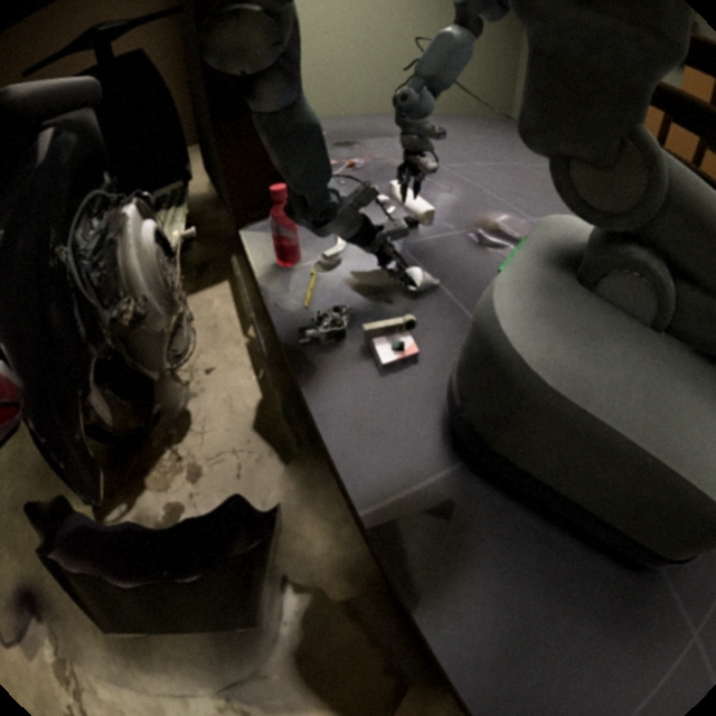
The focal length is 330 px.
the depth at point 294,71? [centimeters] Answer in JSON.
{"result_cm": 28.1}

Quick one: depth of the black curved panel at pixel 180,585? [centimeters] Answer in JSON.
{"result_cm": 28.5}

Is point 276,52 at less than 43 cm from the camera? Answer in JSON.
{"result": true}

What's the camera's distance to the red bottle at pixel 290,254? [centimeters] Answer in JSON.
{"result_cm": 80.8}

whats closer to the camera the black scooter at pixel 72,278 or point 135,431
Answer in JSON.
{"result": "black scooter at pixel 72,278"}

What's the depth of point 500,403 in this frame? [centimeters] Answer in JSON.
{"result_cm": 36.6}

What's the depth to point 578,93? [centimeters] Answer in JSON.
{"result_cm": 22.1}

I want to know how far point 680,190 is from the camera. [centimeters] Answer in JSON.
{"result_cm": 21.6}

